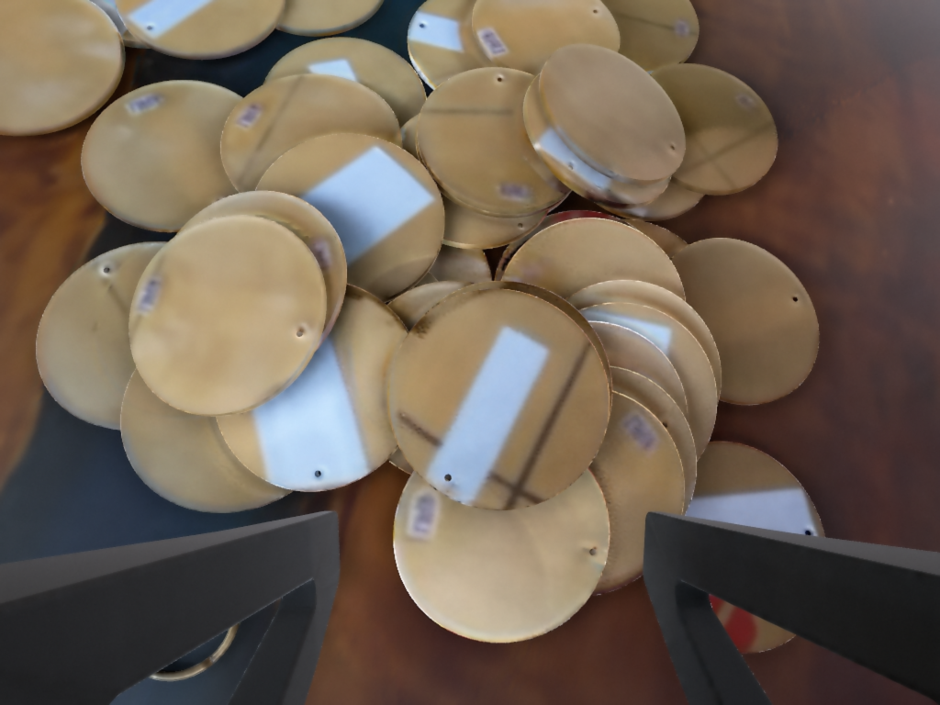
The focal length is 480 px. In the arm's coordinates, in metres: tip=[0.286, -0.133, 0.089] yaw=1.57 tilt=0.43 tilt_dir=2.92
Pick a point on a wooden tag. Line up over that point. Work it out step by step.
Wooden tag: at (231, 297)
Going straight down, the gripper lands at: (481, 536)
Error right in the picture ≈ -0.060 m
Error up in the picture ≈ 0.054 m
Picture right, in the arm's axes = (cos(yaw), sin(yaw)) = (cos(1.57), sin(1.57)) = (0.001, 1.000)
Picture up, in the arm's axes = (-sin(yaw), cos(yaw)) = (-1.000, 0.001)
Move = error right × picture right + error up × picture up = -0.060 × (0.001, 1.000) + 0.054 × (-1.000, 0.001) = (-0.054, -0.060) m
Goal = tip + move = (0.286, -0.133) + (-0.054, -0.060) = (0.232, -0.193) m
Length of the move = √((-0.054)² + (-0.060)²) = 0.081 m
Already lined up (within 0.02 m)? 0.081 ≥ 0.02, so no
